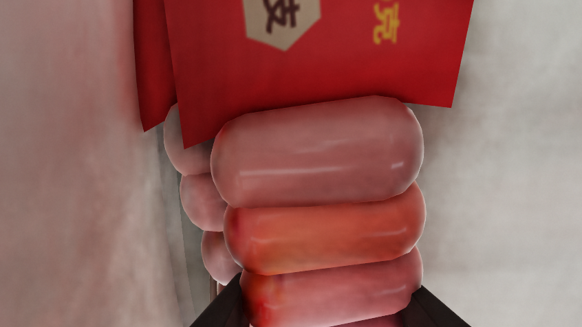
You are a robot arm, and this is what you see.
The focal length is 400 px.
camera range to the spot at (468, 12): 7.5 cm
nearest to cam (the spot at (343, 73)|the spot at (422, 120)): The spot at (343, 73)
distance from camera to the spot at (118, 150): 10.1 cm
deeper of the spot at (433, 220) and the spot at (106, 288): The spot at (433, 220)
camera-to-spot at (480, 275) distance: 15.5 cm
